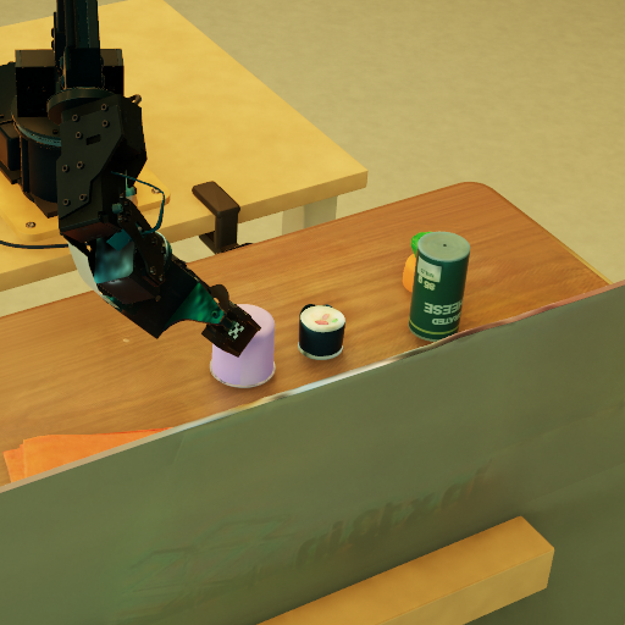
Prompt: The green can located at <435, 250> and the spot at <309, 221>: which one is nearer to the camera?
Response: The green can located at <435, 250>

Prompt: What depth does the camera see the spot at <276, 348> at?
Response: About 1.21 m

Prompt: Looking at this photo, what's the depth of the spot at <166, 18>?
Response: About 1.68 m

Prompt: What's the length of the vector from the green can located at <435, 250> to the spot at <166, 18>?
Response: About 0.61 m

